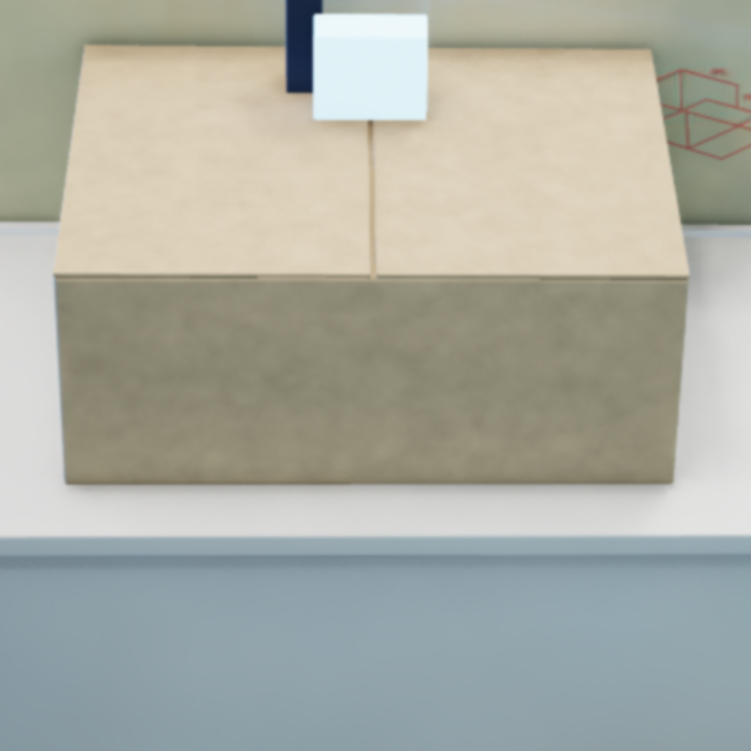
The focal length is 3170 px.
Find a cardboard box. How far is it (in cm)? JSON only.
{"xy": [196, 165], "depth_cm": 261.5}
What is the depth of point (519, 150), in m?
2.65
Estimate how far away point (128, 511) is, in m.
2.56
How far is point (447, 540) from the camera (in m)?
2.55
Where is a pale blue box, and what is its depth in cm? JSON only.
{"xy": [375, 71], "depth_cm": 266.2}
